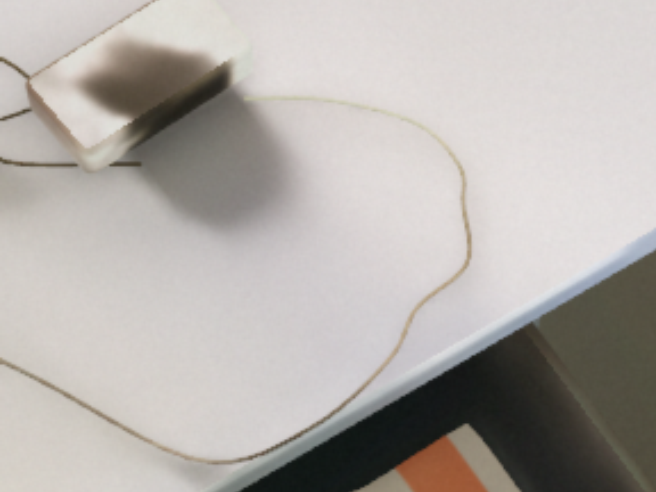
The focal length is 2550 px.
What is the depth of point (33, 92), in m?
1.504
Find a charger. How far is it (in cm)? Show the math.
Pixel: (124, 80)
Endpoints: (43, 123), (248, 37)
Size in pixels = √((248 - 43)² + (123 - 37)²) = 222 px
Physical size ≈ 13.3 cm
Depth = focal length × physical size / size in pixels = 2550 × 13.3 / 222 = 152.8 cm
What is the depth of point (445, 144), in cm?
154.5
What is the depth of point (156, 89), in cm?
151.1
